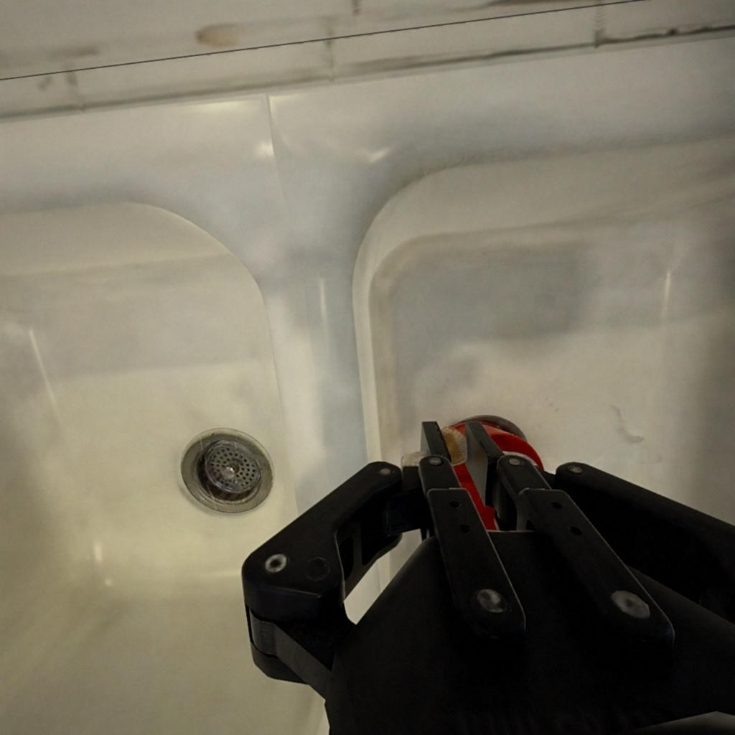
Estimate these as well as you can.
Q1. Who's farther from the camera here, point x=413, y=510 or point x=583, y=520?
A1. point x=413, y=510

Q2. Find the depth of point x=534, y=469.
A2. 11.1 cm

Q3. Which would the camera see as farther away: point x=291, y=649 or point x=415, y=517?
A3. point x=415, y=517

Q4. What's the depth to point x=405, y=613?
A4. 6.6 cm

